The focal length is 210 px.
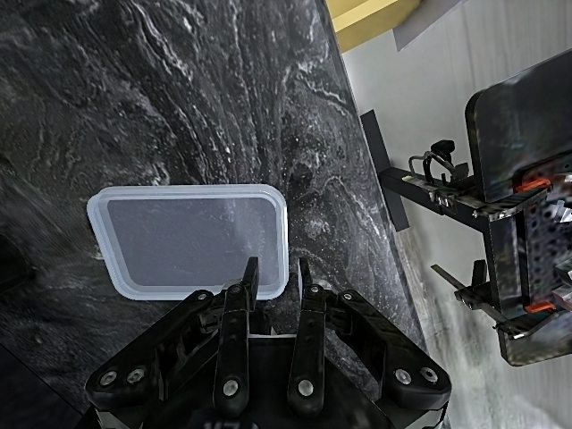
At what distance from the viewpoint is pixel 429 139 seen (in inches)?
40.66

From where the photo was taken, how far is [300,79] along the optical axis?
0.203 metres

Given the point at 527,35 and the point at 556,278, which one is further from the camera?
the point at 527,35

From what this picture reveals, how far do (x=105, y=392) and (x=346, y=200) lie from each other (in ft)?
0.743

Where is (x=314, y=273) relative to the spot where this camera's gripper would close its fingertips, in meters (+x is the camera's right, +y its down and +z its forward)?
(0.042, 0.033, 0.101)

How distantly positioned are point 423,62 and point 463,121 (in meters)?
0.335

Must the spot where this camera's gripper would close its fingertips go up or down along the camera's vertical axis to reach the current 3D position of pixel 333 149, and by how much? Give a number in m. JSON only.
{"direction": "up", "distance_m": 0.110}

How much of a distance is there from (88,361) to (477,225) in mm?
816

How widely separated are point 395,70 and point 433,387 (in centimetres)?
119.4

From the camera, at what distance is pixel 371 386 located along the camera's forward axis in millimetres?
342

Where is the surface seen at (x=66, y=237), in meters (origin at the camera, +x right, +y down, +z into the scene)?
(-0.272, 0.028, 0.264)

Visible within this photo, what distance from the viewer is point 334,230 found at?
0.832ft

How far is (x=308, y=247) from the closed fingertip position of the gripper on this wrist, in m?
0.095

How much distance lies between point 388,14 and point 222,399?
0.400 m

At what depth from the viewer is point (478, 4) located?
860 mm

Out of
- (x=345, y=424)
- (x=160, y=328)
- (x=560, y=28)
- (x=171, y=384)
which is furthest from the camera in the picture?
(x=560, y=28)

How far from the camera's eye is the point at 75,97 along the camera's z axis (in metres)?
0.212

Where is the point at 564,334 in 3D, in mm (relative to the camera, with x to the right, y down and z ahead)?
(586, 253, 448)

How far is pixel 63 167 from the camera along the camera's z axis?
0.236m

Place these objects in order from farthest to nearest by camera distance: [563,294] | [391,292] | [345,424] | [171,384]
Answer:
[563,294] > [391,292] > [171,384] > [345,424]

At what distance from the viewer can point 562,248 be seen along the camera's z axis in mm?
364

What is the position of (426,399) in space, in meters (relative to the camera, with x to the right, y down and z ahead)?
(0.049, 0.065, 0.074)

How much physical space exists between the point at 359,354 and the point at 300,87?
219 mm

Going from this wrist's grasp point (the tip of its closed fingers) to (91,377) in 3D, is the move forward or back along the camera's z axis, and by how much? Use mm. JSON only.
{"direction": "back", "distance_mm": 94}

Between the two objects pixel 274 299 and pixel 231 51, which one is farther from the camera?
pixel 274 299

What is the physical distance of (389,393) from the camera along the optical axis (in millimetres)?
79

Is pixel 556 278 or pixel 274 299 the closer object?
pixel 274 299
